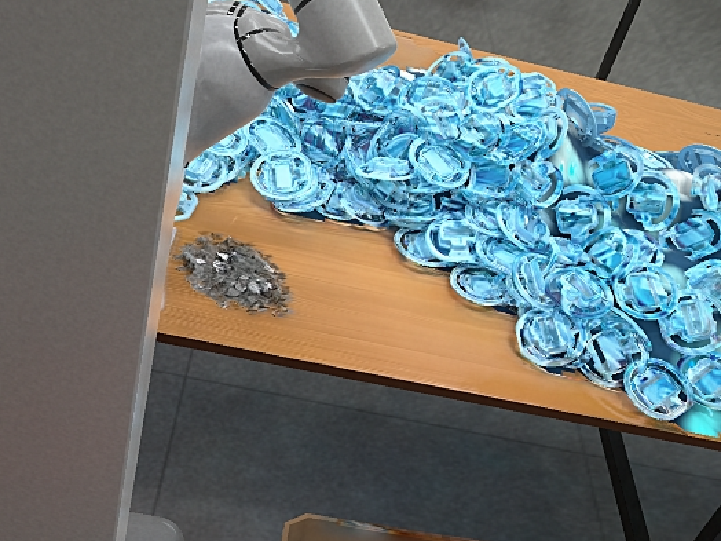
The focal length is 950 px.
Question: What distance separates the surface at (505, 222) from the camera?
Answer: 1.52 m.

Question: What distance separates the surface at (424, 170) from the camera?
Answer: 1.54 m.

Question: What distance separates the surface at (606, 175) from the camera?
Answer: 1.60 m.

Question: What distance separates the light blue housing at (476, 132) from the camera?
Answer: 1.59 m.

